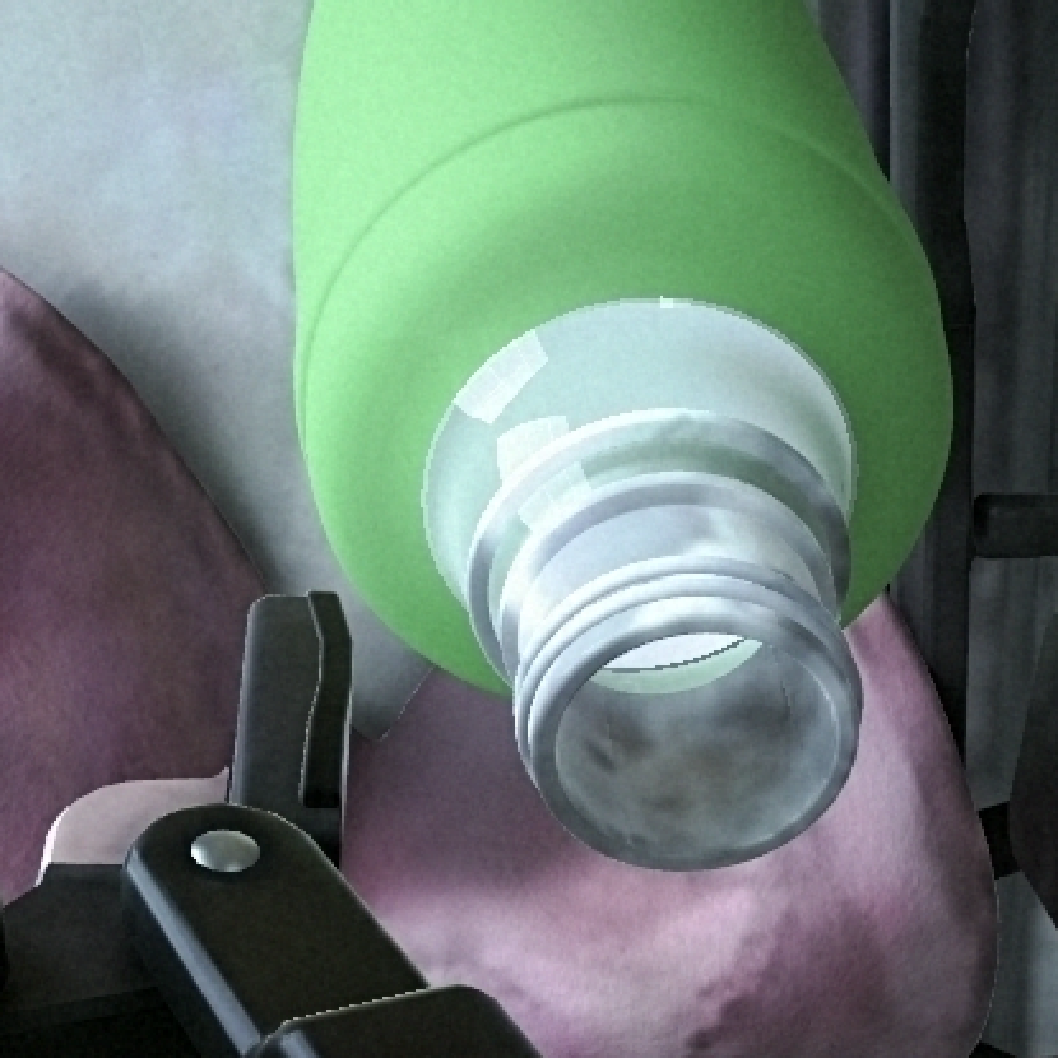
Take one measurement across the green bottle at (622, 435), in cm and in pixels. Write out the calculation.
Real span ≈ 6.2 cm
Edge pixels: (298, 435), (950, 435)
Apparent span = 950 - 298 = 652 px
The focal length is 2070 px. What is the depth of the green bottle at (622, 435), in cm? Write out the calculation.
Distance from the camera = focal length · real span / apparent span = 2070 · 6.2 / 652 = 19.7 cm
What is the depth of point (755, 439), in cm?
17.5
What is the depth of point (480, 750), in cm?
38.6
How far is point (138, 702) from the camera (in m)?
0.367
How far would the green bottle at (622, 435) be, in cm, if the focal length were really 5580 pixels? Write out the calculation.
Distance from the camera = focal length · real span / apparent span = 5580 · 6.2 / 652 = 53.1 cm
